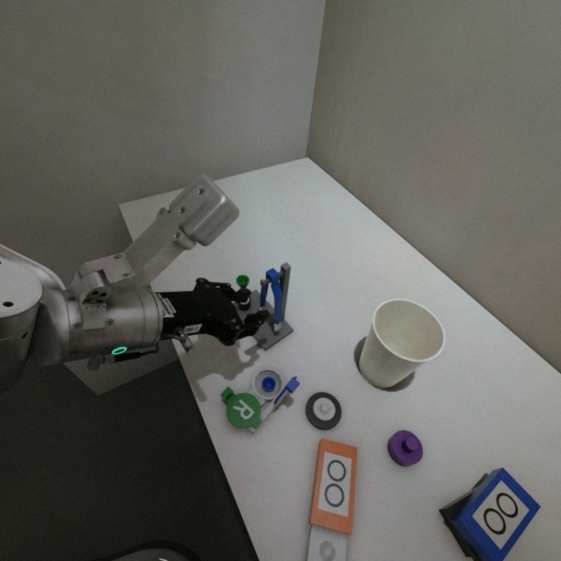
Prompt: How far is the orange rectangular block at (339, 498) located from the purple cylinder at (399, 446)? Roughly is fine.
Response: A string stretched from the orange rectangular block at (339, 498) to the purple cylinder at (399, 446) would measure 10 cm.

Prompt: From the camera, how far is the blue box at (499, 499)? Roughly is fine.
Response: The distance from the camera to the blue box at (499, 499) comes out to 33 cm.

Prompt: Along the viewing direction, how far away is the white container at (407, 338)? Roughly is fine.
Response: The white container at (407, 338) appears at a camera distance of 44 cm.

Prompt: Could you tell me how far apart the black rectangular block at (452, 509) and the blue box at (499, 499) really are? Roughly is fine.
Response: Going straight from the black rectangular block at (452, 509) to the blue box at (499, 499) covers 5 cm.

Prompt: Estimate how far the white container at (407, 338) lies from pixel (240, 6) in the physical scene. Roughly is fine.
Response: Pixel (240, 6) and the white container at (407, 338) sit about 62 cm from each other.

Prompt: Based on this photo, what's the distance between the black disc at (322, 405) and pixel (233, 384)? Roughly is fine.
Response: The black disc at (322, 405) and pixel (233, 384) sit about 13 cm from each other.

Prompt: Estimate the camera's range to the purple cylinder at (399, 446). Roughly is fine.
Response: The purple cylinder at (399, 446) has a depth from the camera of 38 cm.

